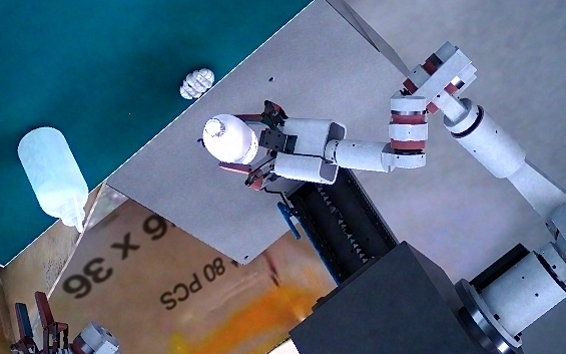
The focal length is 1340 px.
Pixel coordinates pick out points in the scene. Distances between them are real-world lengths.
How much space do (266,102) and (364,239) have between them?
0.821 metres

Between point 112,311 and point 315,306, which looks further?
point 112,311

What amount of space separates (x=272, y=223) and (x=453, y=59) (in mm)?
966

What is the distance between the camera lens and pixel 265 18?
202.2 cm

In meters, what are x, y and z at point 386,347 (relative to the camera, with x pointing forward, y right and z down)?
(2.278, 0.175, 0.288)

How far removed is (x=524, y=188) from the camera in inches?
87.71

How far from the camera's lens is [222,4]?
1.961 meters

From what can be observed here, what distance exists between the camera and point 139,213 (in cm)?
325.8

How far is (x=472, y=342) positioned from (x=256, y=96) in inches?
27.30

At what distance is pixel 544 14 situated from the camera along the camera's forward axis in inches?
137.51

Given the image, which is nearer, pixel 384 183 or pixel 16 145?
pixel 16 145

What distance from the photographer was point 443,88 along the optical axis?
2.070 m

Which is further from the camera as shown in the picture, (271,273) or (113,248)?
(113,248)

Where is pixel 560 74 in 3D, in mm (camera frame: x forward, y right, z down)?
(3721, 766, -282)

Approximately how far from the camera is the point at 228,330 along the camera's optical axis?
3.031 m

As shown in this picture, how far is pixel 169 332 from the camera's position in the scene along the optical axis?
3080 millimetres

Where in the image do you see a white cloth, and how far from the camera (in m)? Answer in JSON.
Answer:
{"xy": [201, 78], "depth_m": 2.028}

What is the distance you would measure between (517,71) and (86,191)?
76.67 inches

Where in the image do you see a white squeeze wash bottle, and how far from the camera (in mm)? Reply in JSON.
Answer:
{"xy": [59, 167], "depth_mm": 1921}
